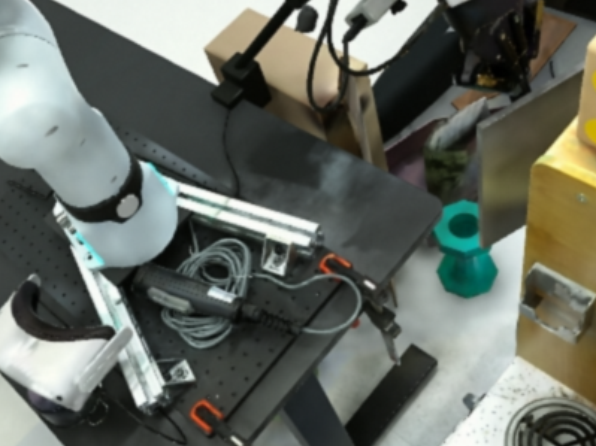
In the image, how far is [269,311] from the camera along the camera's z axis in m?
0.994

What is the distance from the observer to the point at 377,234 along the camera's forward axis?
40.83 inches

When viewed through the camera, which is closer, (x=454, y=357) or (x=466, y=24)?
(x=466, y=24)

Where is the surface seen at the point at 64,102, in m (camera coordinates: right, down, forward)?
(-0.243, -0.126, 0.735)

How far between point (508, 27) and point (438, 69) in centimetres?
127.6

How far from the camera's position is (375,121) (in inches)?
53.65

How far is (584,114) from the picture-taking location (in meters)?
0.654

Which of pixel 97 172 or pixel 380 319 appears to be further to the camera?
pixel 380 319

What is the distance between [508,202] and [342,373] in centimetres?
90.2

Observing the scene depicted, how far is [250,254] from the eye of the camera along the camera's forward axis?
1.027 metres

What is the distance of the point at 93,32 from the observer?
1.433 metres

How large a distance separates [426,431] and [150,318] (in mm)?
796

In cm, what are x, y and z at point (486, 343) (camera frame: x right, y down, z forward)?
(41.3, 26.8, 165.7)

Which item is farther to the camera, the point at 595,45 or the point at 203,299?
the point at 203,299

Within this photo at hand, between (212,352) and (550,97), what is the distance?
524mm

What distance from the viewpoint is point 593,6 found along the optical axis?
210.2 centimetres

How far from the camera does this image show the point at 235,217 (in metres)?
1.042
